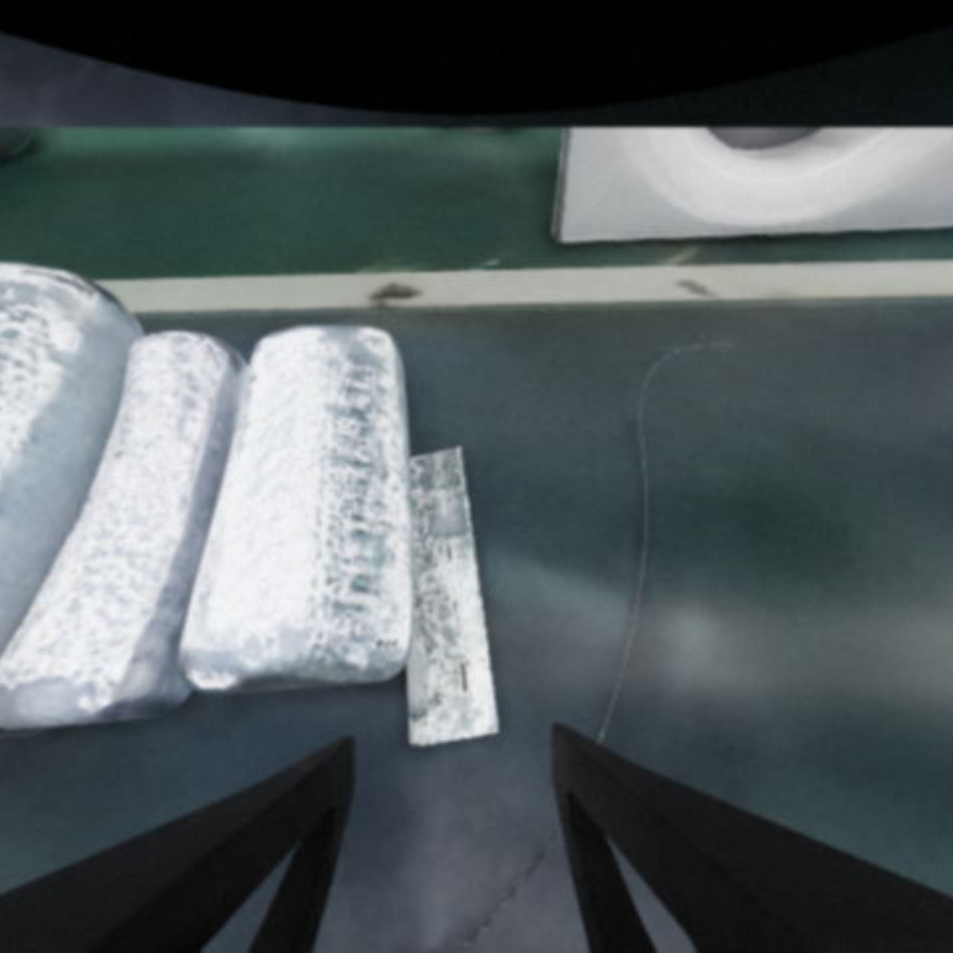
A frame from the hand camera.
Would you mind estimating how wide the white plastic-wrapped package at <334, 509> is (mm)?

Something like 83 mm.

how long the white plastic-wrapped package at <334, 509> is (mm)?

Estimated 159 mm.

Depth reading at the white plastic-wrapped package at <334, 509> (mm)?

About 152 mm.

